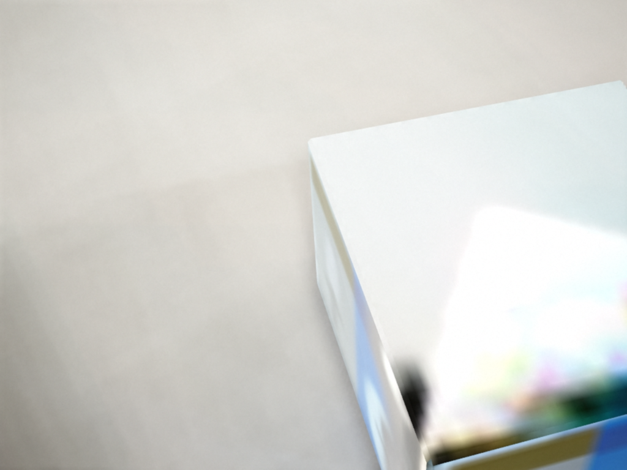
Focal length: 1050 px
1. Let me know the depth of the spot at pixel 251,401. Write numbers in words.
eleven inches
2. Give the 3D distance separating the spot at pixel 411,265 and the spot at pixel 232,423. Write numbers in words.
three inches
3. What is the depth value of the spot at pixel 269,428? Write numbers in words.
eleven inches
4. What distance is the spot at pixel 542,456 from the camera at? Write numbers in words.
eight inches
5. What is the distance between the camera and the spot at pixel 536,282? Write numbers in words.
nine inches
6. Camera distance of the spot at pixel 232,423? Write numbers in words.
eleven inches
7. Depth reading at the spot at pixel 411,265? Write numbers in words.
nine inches
